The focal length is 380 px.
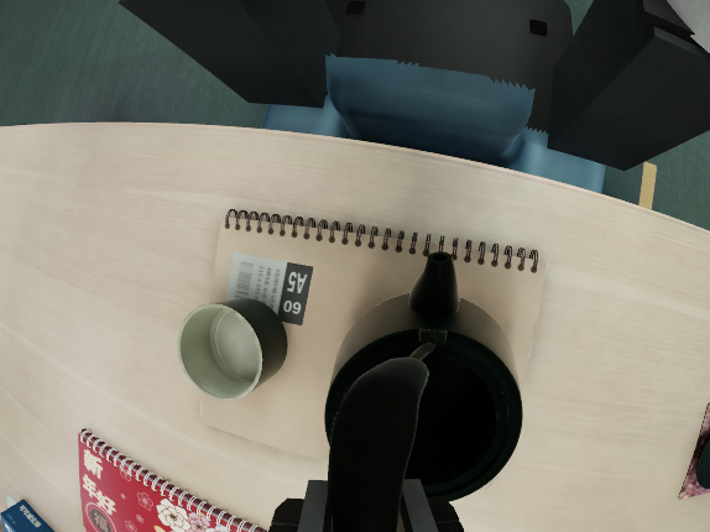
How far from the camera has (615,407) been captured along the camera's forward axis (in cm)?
20.2

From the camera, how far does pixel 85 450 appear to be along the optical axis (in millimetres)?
279

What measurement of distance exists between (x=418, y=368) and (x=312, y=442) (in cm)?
17.1

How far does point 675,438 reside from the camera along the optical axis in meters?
0.190

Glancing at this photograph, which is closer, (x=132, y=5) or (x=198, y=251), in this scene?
(x=198, y=251)

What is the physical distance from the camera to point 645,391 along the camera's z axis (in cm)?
19.7

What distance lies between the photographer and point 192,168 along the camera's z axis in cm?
25.8

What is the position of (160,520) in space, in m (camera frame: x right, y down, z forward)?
(-0.175, 0.231, 0.260)

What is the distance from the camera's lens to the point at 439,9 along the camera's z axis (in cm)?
75.1

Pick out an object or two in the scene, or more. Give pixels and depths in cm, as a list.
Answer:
- black container [424, 370]: 9.2 cm
- small cup [215, 365]: 22.8 cm

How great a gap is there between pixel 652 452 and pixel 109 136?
507mm

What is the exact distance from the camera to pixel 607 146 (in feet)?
1.399

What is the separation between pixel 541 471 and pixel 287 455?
17.8 cm

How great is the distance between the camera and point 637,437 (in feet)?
0.648

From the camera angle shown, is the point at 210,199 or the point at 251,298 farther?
the point at 210,199

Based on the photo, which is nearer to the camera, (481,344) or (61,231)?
(481,344)

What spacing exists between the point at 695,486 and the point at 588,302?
0.665 ft

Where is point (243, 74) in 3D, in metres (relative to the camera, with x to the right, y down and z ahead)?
(-0.159, -0.273, 0.481)
